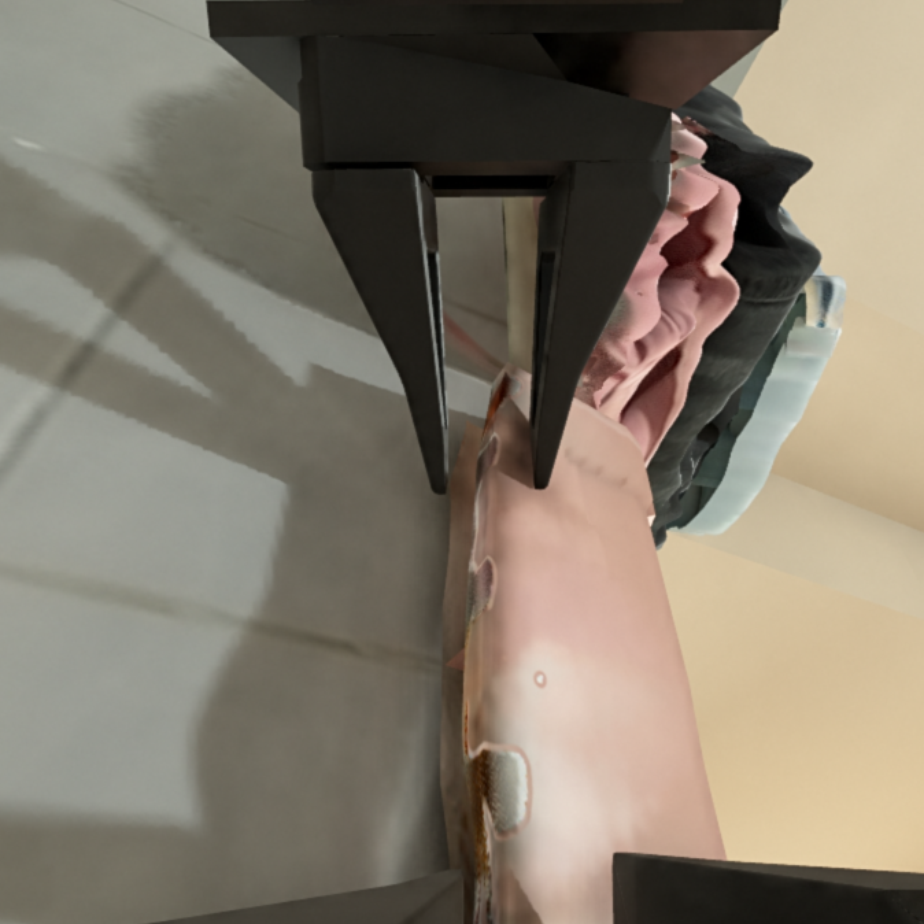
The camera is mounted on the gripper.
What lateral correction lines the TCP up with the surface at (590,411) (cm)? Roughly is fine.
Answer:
3 centimetres to the right
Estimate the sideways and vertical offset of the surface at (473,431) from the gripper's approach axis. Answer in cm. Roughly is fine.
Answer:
1 centimetre to the left; 9 centimetres up
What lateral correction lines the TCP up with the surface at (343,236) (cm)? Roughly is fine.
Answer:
4 centimetres to the left
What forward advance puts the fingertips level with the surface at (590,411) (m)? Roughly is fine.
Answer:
0.10 metres
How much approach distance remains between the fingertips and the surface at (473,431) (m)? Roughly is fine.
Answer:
0.10 metres
